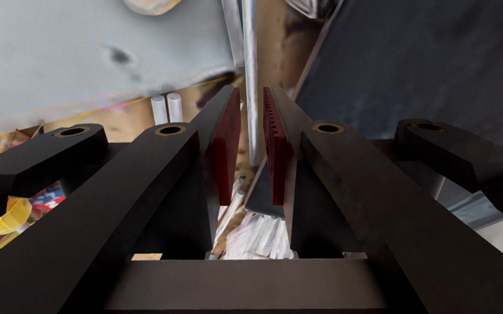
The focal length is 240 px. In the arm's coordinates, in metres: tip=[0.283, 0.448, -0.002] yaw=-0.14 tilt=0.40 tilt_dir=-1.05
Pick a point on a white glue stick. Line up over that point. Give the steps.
White glue stick: pixel (251, 25)
Spot straight below the gripper: (235, 75)
Gap right in the image ≈ 0.008 m
Gap up in the image ≈ 0.032 m
Image right, in the arm's axes = (cos(yaw), sin(yaw)) = (cos(-0.14), sin(-0.14)) = (0.990, -0.140)
Image up, in the arm's axes = (-sin(yaw), cos(yaw)) = (0.140, 0.990)
Move = gap right × image right + gap up × image up = 0.008 × (0.990, -0.140) + 0.032 × (0.140, 0.990) = (0.012, 0.031) m
Target = tip + move = (0.283, 0.448) + (0.012, 0.031) = (0.295, 0.479) m
Length of the move = √(0.012² + 0.031²) = 0.033 m
Lined up already (within 0.02 m)? 0.033 ≥ 0.02, so no
